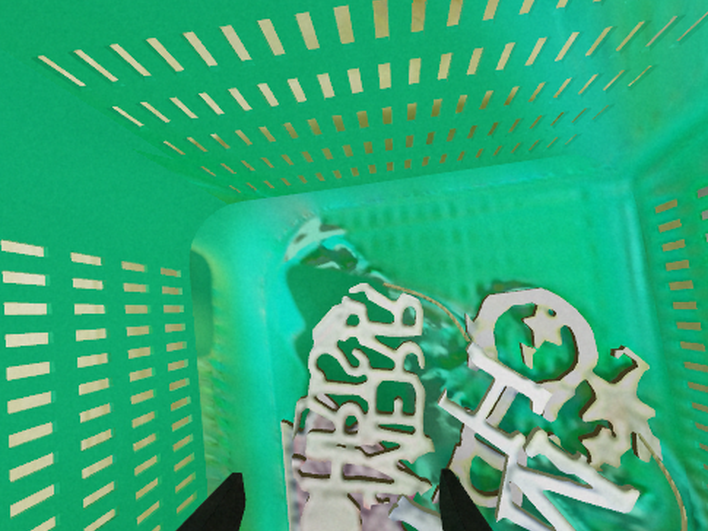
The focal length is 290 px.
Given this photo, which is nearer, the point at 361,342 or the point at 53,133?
the point at 53,133

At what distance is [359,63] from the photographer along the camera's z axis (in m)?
0.069

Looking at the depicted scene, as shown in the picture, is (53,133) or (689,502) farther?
(689,502)

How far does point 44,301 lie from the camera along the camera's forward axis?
3.50 inches

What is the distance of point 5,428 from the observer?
0.081 meters

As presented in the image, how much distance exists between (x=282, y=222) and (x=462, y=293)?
88 mm

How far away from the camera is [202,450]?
13.6cm

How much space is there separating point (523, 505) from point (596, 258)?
110 millimetres

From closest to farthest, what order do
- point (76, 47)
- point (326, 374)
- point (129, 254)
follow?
point (76, 47)
point (129, 254)
point (326, 374)

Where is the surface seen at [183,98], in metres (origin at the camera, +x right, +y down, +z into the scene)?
(-0.045, -0.045, 0.076)

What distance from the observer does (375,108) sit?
83 millimetres

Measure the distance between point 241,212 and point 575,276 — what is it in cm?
15.3

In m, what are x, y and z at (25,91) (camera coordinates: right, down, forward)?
(-0.078, -0.042, 0.070)

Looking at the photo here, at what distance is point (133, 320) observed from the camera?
0.367ft

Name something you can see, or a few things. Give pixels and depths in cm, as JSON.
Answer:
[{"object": "flat ornament", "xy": [626, 412], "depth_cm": 11.5}]

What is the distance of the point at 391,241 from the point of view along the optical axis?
128 millimetres

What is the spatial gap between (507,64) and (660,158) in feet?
0.269

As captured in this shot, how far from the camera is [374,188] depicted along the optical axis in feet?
0.417
